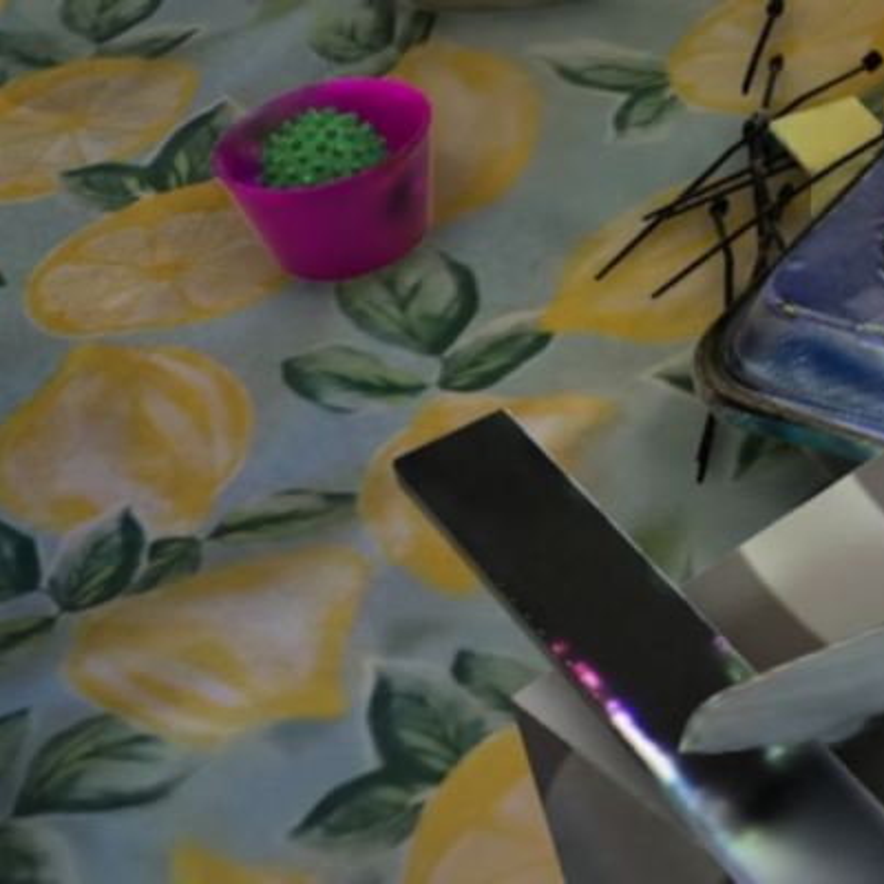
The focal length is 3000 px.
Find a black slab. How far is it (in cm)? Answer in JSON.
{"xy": [635, 686], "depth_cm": 44.2}
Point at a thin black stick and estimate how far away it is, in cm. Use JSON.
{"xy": [876, 56], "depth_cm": 81.9}
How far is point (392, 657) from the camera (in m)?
0.67
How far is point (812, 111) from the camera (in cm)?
79.9
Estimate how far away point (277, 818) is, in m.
0.63
